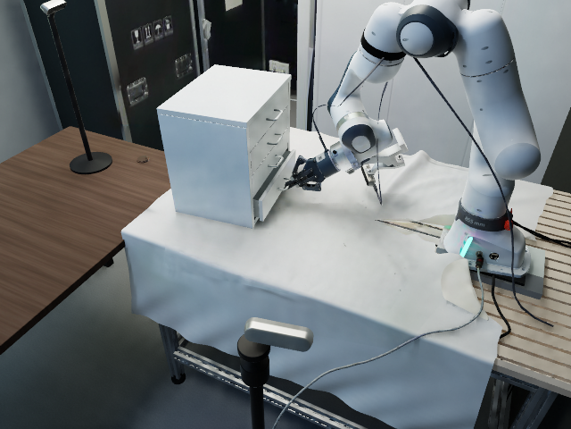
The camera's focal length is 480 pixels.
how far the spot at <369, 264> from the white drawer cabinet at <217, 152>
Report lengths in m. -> They're about 0.51 meters apart.
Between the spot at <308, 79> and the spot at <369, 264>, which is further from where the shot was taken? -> The spot at <308, 79> is more distant.
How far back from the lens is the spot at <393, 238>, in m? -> 1.38 meters, roughly.
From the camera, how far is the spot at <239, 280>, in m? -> About 1.27 meters.
